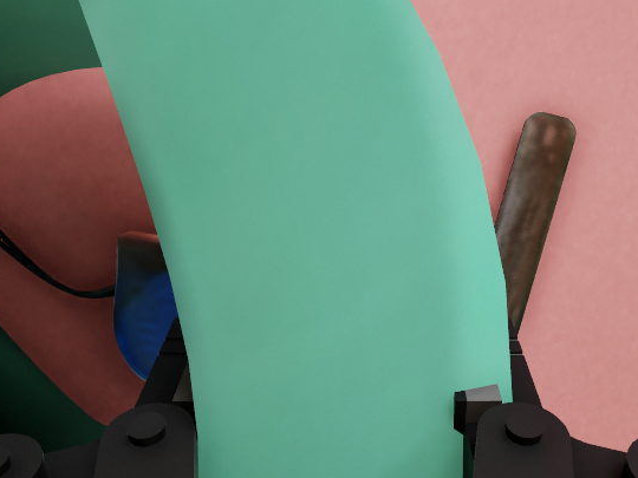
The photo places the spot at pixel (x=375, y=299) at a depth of nine centimetres.
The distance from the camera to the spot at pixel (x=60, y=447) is twenty-five centimetres.
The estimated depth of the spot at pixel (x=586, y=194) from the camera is twenty-seven centimetres.
